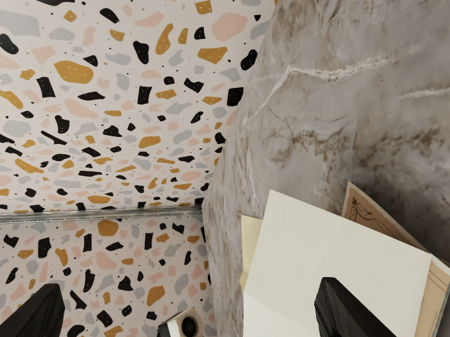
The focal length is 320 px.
My fingers vs the spot at x=396, y=90: how far apart, left to right? Use a full sentence.
Taken left-right from the claw, the spot at x=396, y=90 is located 16.6 cm to the right.
Report the distance the spot at x=307, y=245 lies ahead of the fingertips along the gripper's heading. Use a full sentence.
In the pointing direction, the distance still to close between the jaws and the spot at x=307, y=245 is 11.1 cm.
Where's the spot at x=307, y=245 relative to the claw, left or right? Use a full sentence.
With respect to the fingers, the spot at x=307, y=245 is located on the right.
How much farther forward along the approach axis is the spot at x=396, y=90 than the fingertips? Use a full sentence.
Depth-wise, along the approach, the spot at x=396, y=90 lies in front of the fingers by 17.6 cm.
